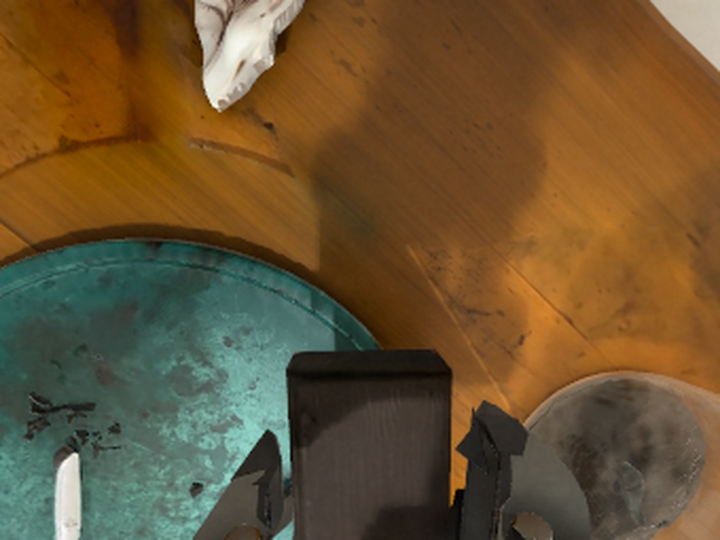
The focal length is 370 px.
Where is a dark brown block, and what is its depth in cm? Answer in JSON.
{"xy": [369, 454], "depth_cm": 13.0}
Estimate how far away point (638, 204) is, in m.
0.199
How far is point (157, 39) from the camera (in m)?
0.175
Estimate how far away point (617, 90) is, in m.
0.188
